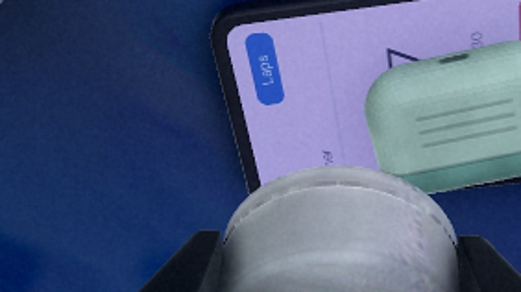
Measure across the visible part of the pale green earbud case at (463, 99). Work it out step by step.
Actual span ≈ 4.4 cm
Edge pixels: (454, 51), (480, 184)
Apparent span = √((480 - 454)² + (184 - 51)²) = 136 px
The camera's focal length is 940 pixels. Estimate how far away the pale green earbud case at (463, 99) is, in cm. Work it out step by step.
Depth = focal length × actual span / apparent span = 940 × 4.4 / 136 = 30.4 cm
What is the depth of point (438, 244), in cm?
11.0
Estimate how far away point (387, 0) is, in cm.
28.1
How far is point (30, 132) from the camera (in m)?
0.325
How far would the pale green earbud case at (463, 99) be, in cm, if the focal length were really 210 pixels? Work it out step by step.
Depth = focal length × actual span / apparent span = 210 × 4.4 / 136 = 6.8 cm
